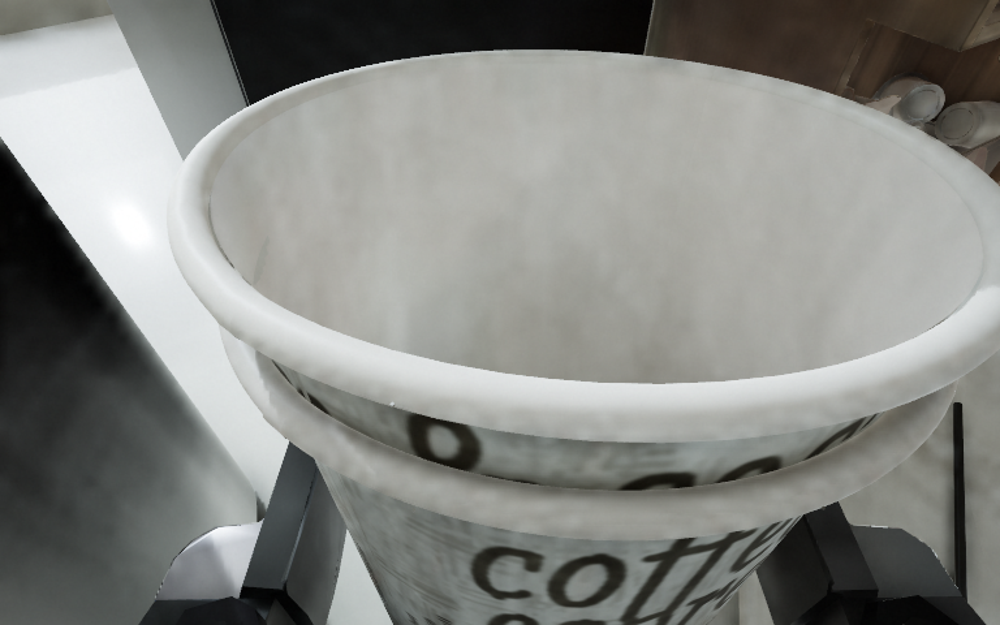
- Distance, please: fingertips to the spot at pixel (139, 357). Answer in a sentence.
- Distance is 114 millimeters.
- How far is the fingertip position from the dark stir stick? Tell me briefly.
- Around 217 millimeters to the dark stir stick.
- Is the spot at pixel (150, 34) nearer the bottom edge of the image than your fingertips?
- No.
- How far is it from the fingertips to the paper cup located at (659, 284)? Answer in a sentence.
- The gap is 30 millimeters.
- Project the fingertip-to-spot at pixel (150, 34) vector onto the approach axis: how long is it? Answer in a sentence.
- The spot at pixel (150, 34) is 196 millimeters ahead.
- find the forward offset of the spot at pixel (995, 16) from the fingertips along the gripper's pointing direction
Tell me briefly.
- Around 174 millimeters to go.
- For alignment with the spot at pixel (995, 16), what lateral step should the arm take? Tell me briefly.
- Just about 195 millimeters right.
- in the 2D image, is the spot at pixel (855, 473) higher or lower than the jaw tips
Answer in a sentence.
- The spot at pixel (855, 473) is lower in the 2D image.
